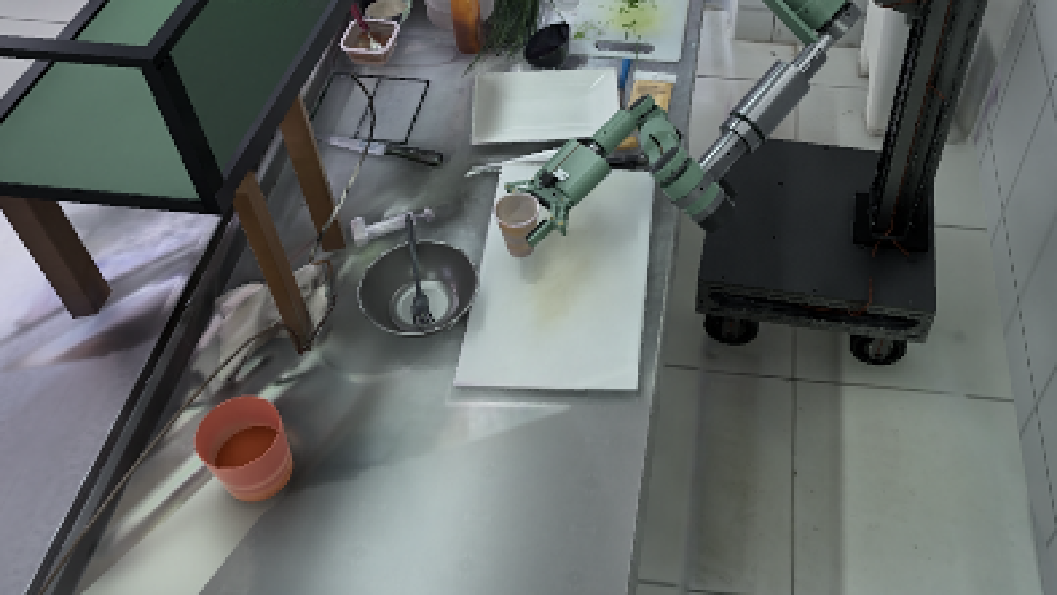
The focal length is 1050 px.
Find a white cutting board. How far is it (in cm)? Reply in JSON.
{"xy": [613, 22], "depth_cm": 236.2}
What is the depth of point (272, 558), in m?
1.525
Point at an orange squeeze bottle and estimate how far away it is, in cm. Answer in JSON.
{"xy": [462, 28], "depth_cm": 223.8}
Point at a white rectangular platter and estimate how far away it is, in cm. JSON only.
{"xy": [564, 97], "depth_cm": 219.1}
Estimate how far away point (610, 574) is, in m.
1.510
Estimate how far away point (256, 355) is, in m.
1.765
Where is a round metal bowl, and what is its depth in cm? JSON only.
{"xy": [390, 304], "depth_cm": 183.3}
